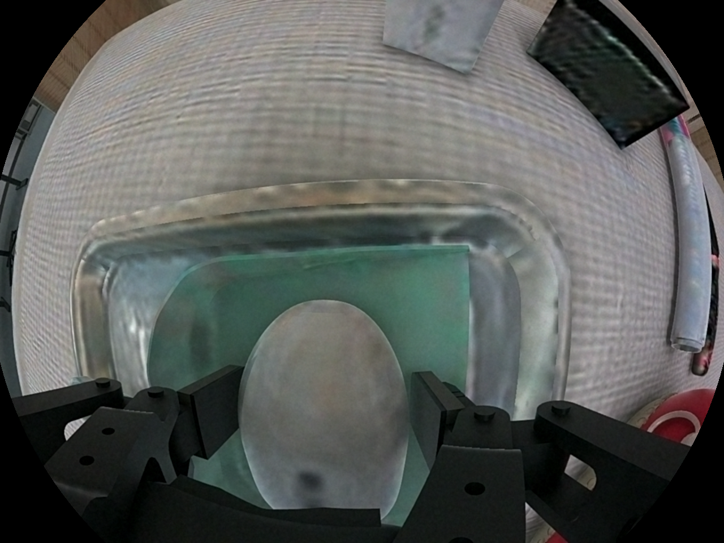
Roughly how far is the surface at column 207, row 314 from the surface at column 384, row 287 in the actual scene? Use a full sentence. The Euclidean distance from the surface at column 207, row 314 to the surface at column 384, row 287 measures 7.5cm.
Check if the surface at column 392, row 471 is closer to camera than the surface at column 185, row 483. (Y/N) N
Distance of the black box at pixel column 552, row 55 from the lens? Use a full sentence. From the viewpoint of this photo, the black box at pixel column 552, row 55 is 10.0cm away.
Is the surface at column 169, row 266 at a shallower depth than the white computer mouse at pixel column 302, row 365? (Y/N) N
